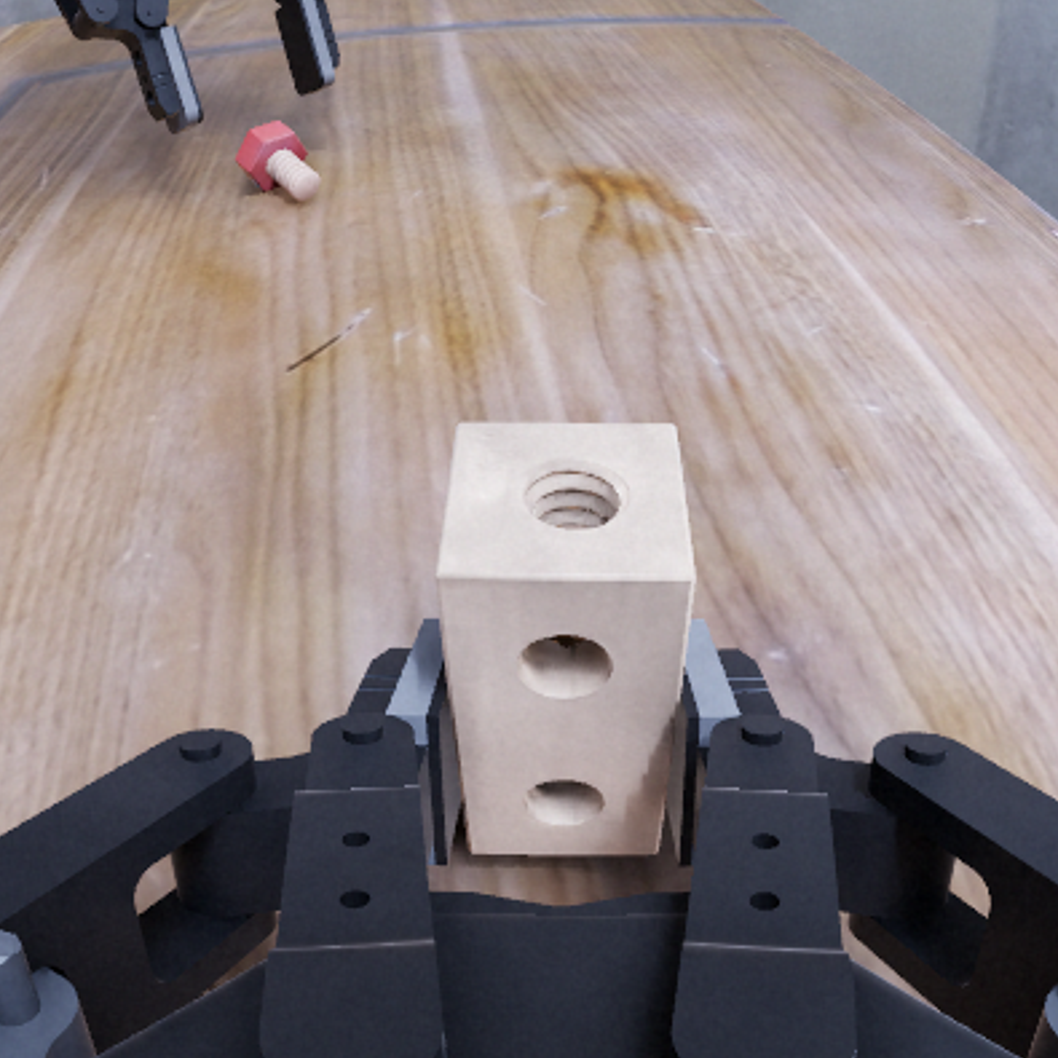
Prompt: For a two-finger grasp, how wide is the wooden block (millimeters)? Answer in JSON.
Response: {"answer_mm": 29}

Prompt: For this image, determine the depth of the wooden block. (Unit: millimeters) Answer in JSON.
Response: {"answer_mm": 136}

